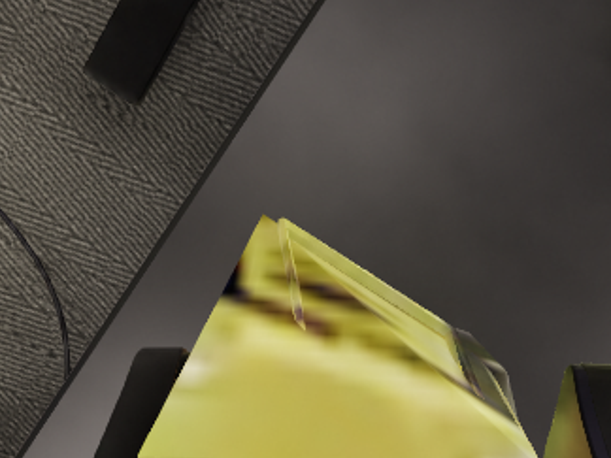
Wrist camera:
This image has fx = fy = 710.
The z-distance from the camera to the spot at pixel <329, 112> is 8.7 in.
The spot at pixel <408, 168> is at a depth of 8.7 in.
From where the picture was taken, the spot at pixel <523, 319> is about 8.7 in away.
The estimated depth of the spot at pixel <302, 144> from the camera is 8.7 in.
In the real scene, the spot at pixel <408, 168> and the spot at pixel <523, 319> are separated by 2.4 in, point to point.
